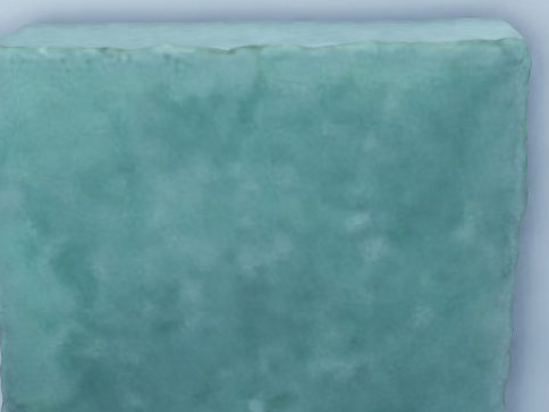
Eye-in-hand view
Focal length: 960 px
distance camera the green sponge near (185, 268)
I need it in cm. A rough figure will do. 11 centimeters
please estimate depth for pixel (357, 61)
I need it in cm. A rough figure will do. 10 centimeters
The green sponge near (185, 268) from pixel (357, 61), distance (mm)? 30 millimeters
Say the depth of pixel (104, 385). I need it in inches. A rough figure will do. 5 inches
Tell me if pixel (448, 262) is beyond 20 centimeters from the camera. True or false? false
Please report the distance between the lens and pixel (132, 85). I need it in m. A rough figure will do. 0.10 meters
